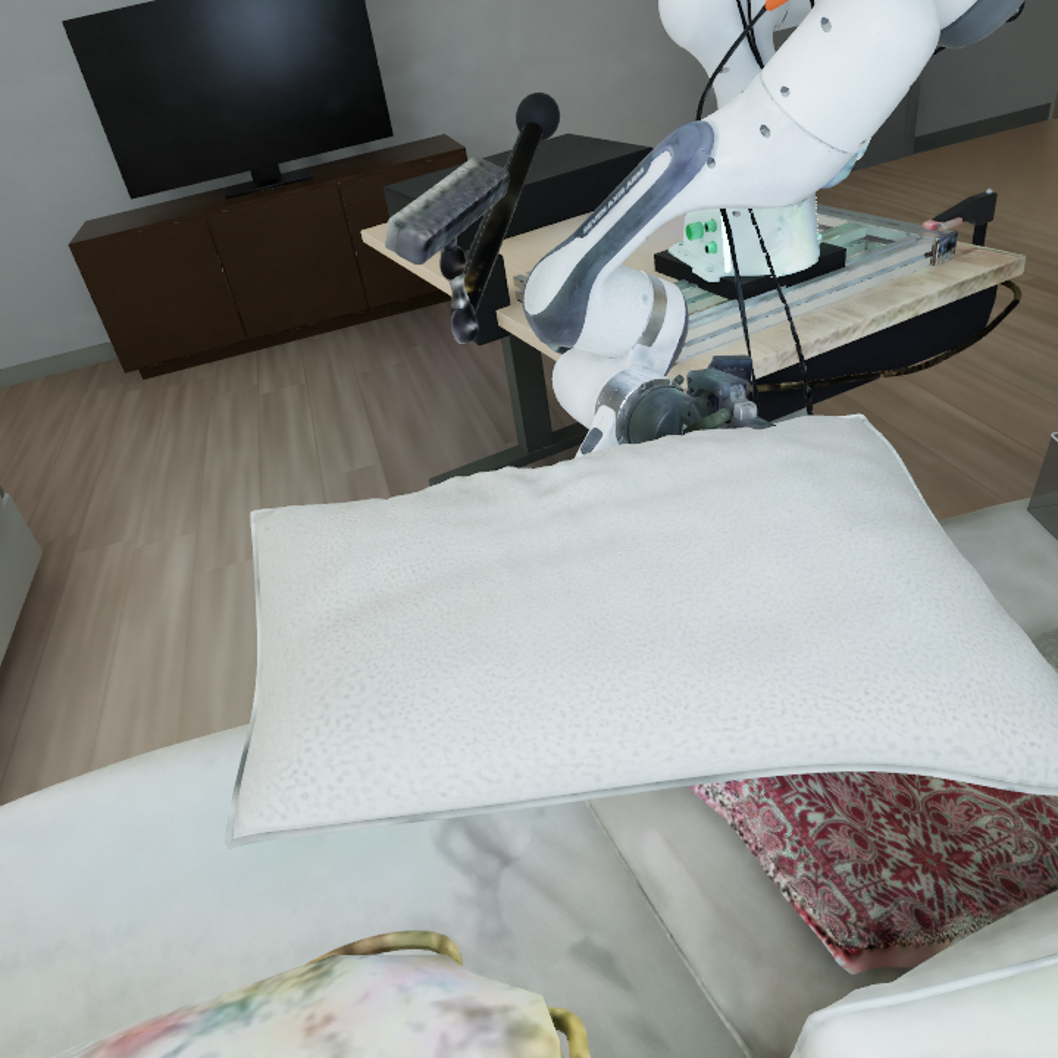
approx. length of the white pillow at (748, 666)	511 mm
